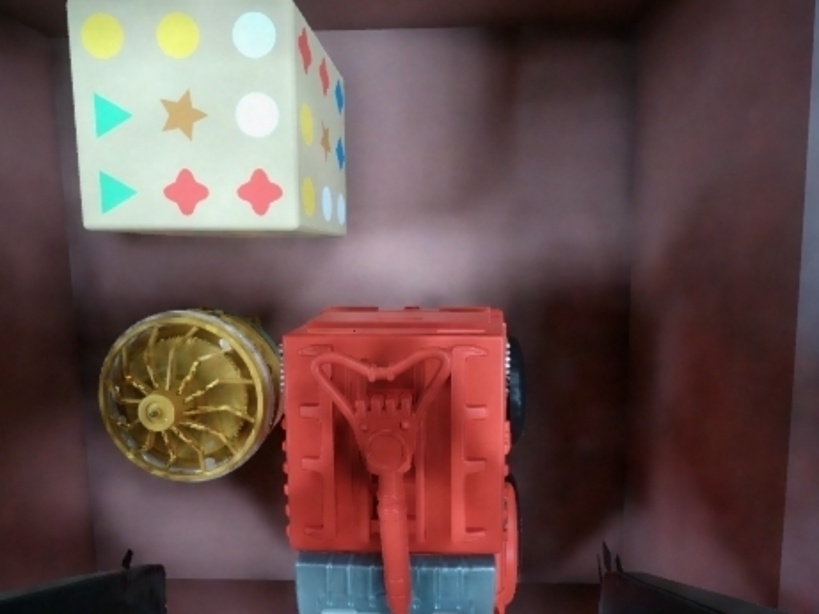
1. The patterned cube — left of the gripper or not?
Yes
2. how much up/down does the arm need to go, in the tool frame, to face the small yellow round toy at [183, 417] straight on
I need it in centimeters. A rough figure will do. Just the number. Positive means down.
-2
3. Estimate the gripper-frame move that brings the fingertips to point [421, 268]. I need it in centimeters. A rough figure will do. Just the number. Use signs: + is right and down and forward.
(0, -6, 8)
4. How far is the red toy vehicle from me, looking through this camera in centimeters? A rough figure will do. Just the number.
10
5. If I'm looking through this camera, how far away is the patterned cube in centimeters? A rough figure will do. Just the number.
11
6. I'm aiming for the small yellow round toy at [183, 417]: left or right from here?
left
7. L/R offset to the red toy vehicle from the tips in centimeters? A rough figure will do. Just the number. Use signs: + is right.
1
8. If the hand keeps moving straight where it points, how far until the fingertips are level with the small yellow round toy at [183, 417] in centimeters? A rough figure will do. Just the number.
5
